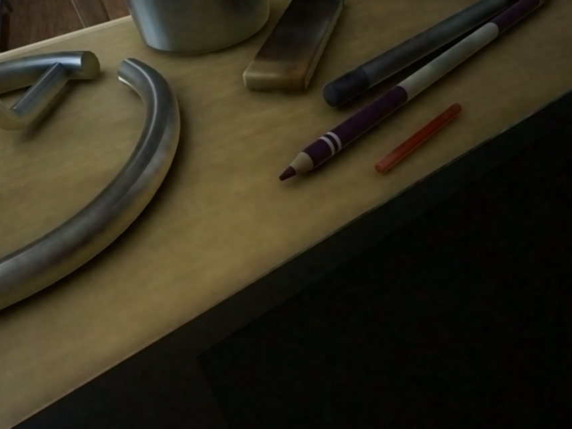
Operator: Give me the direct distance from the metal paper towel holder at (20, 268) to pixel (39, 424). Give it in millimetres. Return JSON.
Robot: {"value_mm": 42}
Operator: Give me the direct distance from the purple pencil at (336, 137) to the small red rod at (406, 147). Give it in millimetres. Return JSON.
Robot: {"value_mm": 22}
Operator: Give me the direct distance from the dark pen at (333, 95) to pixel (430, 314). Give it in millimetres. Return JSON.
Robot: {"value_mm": 87}
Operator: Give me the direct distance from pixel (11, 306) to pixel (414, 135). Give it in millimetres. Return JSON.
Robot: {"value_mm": 126}
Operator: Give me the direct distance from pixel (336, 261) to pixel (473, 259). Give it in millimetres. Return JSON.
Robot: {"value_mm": 27}
